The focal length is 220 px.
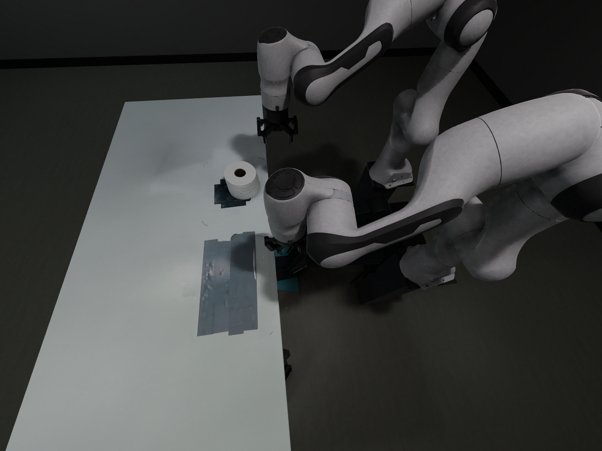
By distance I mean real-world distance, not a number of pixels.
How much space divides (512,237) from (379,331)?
1132 mm

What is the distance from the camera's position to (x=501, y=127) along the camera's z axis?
0.285 meters

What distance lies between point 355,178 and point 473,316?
1.339 meters

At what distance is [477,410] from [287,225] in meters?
1.696

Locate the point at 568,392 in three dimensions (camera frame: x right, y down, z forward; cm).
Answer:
(160.1, 99.9, 130.6)

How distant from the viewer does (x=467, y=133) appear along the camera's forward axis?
0.305 metres

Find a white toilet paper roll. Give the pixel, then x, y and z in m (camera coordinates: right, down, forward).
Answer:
(244,189), at (-0.232, -0.150, 0.901)

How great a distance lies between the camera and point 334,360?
133.8cm

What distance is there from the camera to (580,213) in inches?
12.19

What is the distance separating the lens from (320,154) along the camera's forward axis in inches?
82.14

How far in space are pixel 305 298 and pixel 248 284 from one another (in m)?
0.782

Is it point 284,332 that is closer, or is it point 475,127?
point 475,127

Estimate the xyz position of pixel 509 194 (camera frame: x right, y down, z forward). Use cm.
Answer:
(45.4, -6.7, 47.7)

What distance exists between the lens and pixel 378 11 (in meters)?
0.490

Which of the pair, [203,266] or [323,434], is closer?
[203,266]

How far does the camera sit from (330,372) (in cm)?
131.0

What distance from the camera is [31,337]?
134.0 cm

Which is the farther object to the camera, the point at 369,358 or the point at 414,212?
the point at 369,358
